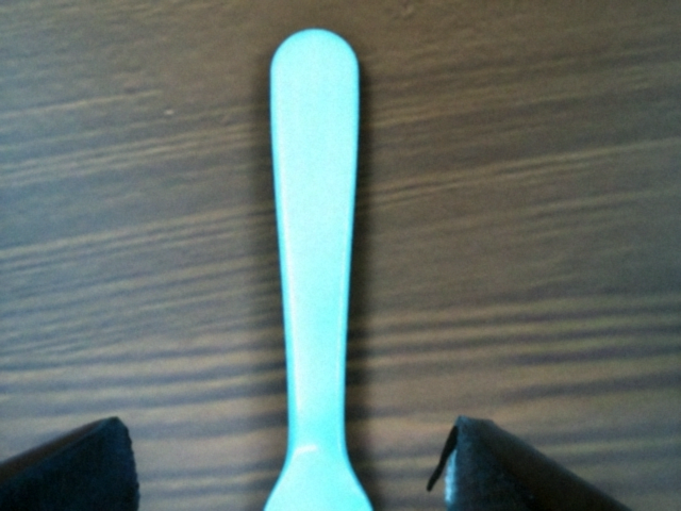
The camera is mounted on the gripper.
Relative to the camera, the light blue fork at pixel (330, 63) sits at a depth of 0.14 meters.
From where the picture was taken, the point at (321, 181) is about 0.13 meters away.
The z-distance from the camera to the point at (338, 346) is 0.12 meters.
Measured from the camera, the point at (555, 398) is 0.13 meters away.
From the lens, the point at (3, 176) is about 0.14 meters away.
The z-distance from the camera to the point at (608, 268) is 0.14 meters.
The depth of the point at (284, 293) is 0.12 meters.
